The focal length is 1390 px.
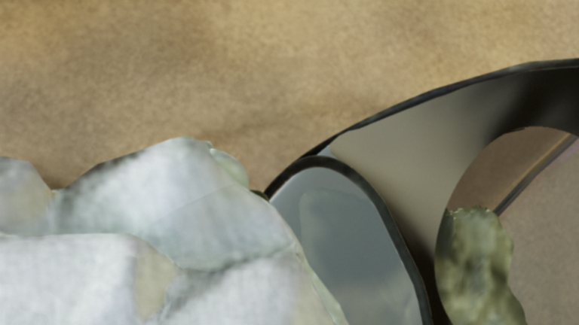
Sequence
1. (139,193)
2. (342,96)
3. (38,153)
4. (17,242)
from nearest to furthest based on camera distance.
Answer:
(17,242)
(139,193)
(38,153)
(342,96)

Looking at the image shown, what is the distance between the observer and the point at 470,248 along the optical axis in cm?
151.4

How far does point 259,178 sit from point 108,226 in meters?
0.681

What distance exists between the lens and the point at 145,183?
105.6 centimetres

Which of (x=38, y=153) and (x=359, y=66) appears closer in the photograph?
(x=38, y=153)

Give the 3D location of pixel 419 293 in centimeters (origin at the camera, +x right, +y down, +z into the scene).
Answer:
(10.1, 10.2, 107.7)

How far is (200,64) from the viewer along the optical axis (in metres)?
1.756

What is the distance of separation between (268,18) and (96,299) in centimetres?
91.9

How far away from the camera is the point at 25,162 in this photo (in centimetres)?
106.4

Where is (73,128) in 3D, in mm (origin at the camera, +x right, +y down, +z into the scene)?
(-260, -41, 1669)

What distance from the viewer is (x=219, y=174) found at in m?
1.080

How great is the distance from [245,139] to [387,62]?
240 millimetres

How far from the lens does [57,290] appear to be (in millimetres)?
958

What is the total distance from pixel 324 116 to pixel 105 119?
289mm

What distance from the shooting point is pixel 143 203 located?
1.054m

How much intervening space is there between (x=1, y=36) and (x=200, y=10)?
260 mm

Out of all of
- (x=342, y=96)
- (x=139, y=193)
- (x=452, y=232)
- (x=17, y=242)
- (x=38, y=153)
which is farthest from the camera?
(x=342, y=96)

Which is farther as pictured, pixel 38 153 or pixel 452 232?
pixel 38 153

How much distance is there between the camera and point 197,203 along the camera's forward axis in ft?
3.497

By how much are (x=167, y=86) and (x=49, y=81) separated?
0.148m

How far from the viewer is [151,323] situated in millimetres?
959

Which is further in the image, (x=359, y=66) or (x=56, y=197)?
(x=359, y=66)

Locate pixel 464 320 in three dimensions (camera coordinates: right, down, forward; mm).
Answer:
(189, 170, 1495)
